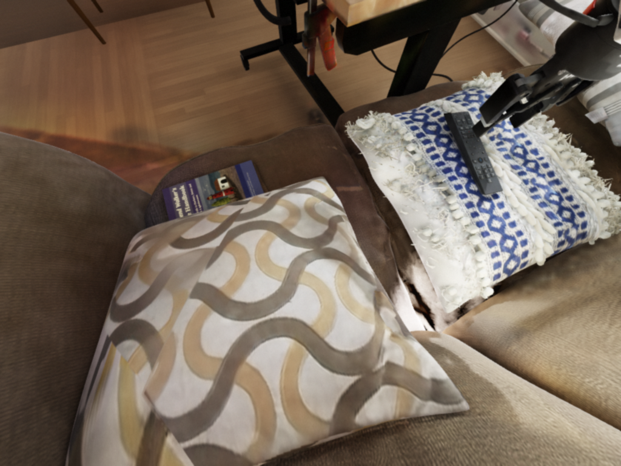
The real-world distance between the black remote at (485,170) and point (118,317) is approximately 25.3 inches.
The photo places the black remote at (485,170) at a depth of 15.2 inches.
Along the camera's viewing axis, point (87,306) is 12.6 inches out.
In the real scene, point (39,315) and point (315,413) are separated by 14.5 inches, point to point.
